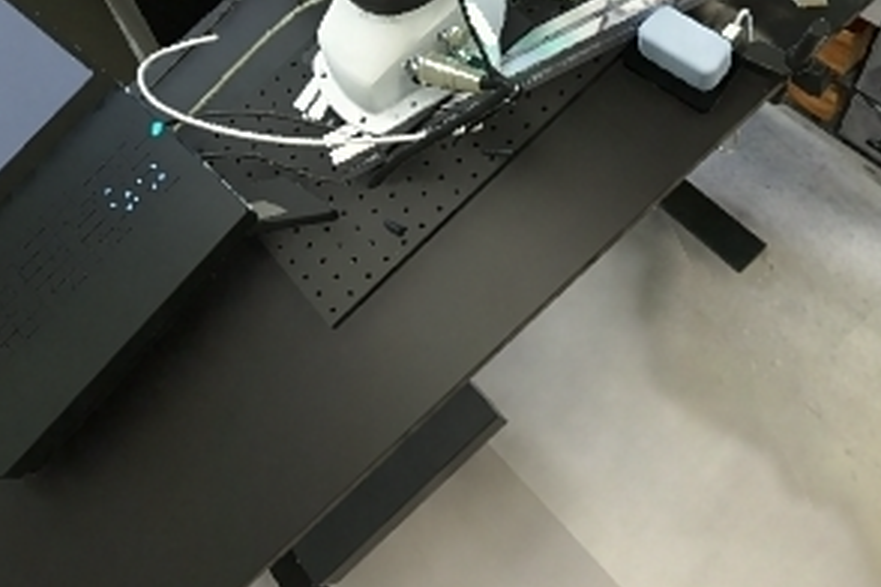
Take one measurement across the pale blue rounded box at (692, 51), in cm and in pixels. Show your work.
Real size: about 9.2 cm
Endpoints: (644, 22), (724, 71)
Size in pixels = sqrt((724 - 644)^2 + (71 - 22)^2) = 94 px
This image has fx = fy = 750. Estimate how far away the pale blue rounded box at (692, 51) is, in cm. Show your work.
Depth = focal length * real size / size in pixels = 750 * 9.2 / 94 = 73.4 cm
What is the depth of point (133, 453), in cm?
79.8
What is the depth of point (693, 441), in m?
1.30
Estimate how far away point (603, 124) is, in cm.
77.6
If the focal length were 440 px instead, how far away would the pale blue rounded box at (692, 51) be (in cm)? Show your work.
Depth = focal length * real size / size in pixels = 440 * 9.2 / 94 = 43.1 cm
